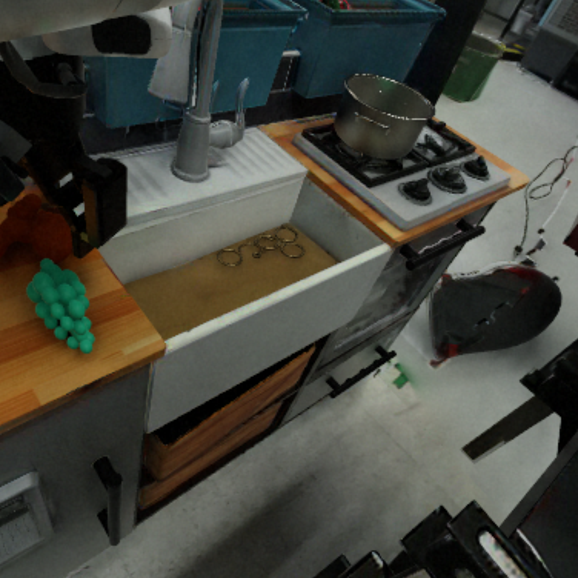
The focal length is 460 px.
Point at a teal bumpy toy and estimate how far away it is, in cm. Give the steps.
Pixel: (60, 295)
Edge pixels: (40, 269), (92, 351)
Span in the image = √((92 - 40)² + (351 - 269)²) = 97 px
True span ≈ 7.7 cm
Distance = focal length × true span / span in the image = 460 × 7.7 / 97 = 36.5 cm
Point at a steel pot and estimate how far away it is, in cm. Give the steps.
Pixel: (388, 102)
Edge pixels: (339, 106), (422, 127)
Span in the image = √((422 - 339)² + (127 - 106)²) = 86 px
True span ≈ 11.1 cm
Distance = focal length × true span / span in the image = 460 × 11.1 / 86 = 59.4 cm
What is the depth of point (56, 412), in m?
0.35
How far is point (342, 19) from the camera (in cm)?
57.7
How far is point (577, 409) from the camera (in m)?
0.35
